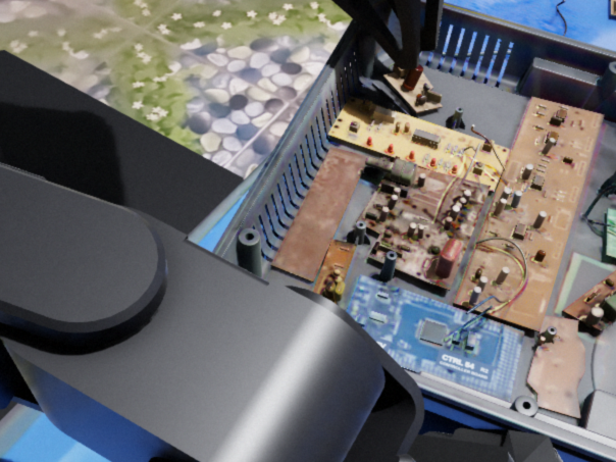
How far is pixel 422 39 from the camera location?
52.7cm

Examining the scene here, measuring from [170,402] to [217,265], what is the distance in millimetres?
45

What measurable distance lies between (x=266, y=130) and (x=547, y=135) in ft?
3.33

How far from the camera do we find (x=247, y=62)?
161.4 cm

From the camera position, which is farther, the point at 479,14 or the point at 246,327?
the point at 479,14

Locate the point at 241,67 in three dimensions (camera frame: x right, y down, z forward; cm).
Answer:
(-14.3, -33.9, 160.4)

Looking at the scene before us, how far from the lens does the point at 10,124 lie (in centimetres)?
114.1

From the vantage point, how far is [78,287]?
193 millimetres

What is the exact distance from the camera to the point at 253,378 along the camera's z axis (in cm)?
19.4

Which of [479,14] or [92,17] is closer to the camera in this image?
[479,14]

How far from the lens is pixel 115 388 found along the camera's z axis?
0.619 ft

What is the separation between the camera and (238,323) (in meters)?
0.20

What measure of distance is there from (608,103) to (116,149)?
2.533 feet

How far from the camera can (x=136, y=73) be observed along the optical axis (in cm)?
159.1

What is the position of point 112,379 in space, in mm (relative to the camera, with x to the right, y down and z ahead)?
(-52, 40, 190)

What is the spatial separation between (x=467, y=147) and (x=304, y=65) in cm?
115.3

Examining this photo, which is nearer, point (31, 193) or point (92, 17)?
point (31, 193)
